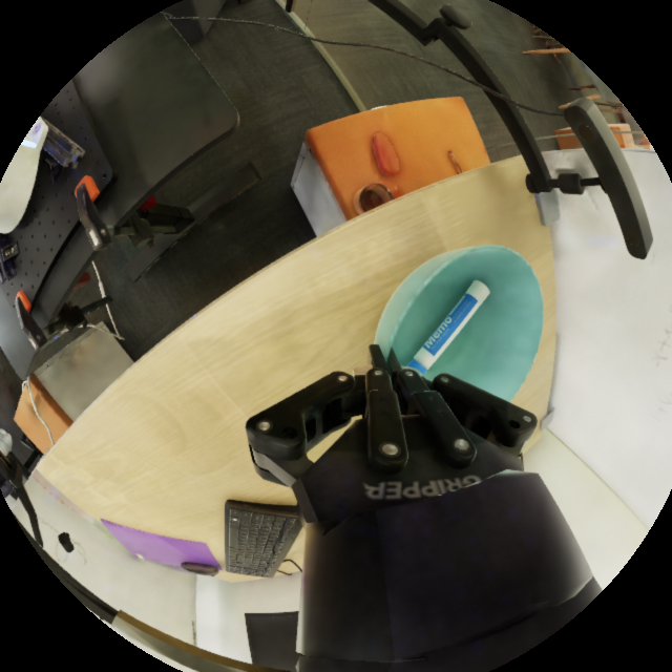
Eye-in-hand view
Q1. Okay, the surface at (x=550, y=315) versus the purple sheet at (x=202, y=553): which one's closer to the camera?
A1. the surface at (x=550, y=315)

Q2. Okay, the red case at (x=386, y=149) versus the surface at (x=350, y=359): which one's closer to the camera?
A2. the surface at (x=350, y=359)

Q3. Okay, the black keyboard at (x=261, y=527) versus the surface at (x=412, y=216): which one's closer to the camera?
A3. the surface at (x=412, y=216)

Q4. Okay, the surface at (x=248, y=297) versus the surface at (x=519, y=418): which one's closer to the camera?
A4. the surface at (x=519, y=418)

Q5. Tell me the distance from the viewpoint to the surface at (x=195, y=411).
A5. about 260 millimetres

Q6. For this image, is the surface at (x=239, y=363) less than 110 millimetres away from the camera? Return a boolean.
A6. false

